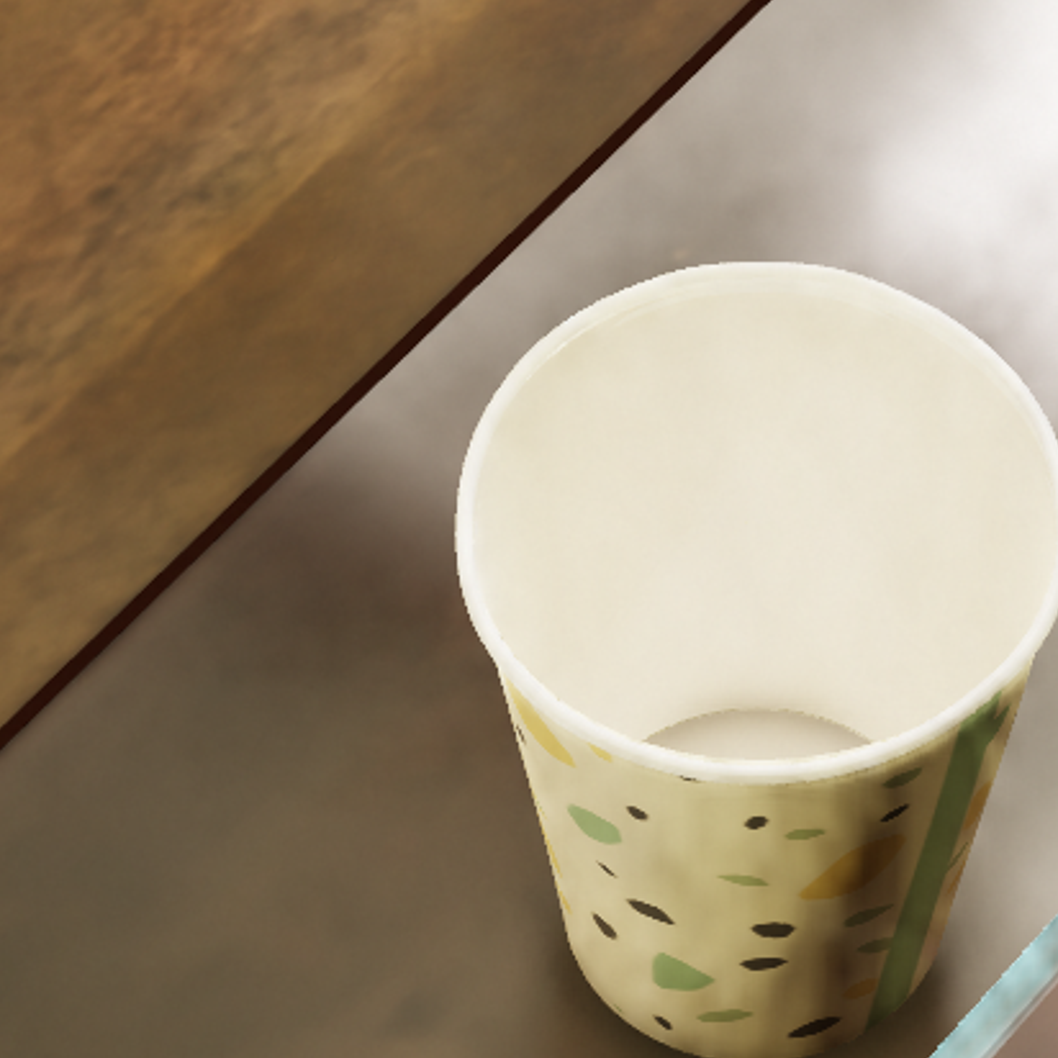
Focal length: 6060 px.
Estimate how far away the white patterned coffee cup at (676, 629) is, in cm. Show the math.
Actual size ≈ 8.4 cm
Opposite edges: (457, 551), (1005, 747)
Size in the image = √((1005 - 457)² + (747 - 551)²) = 582 px
Distance = focal length × actual size / size in the image = 6060 × 8.4 / 582 = 87.5 cm
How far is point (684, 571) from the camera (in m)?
0.93
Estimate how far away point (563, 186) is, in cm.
103.4
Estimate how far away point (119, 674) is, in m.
0.98
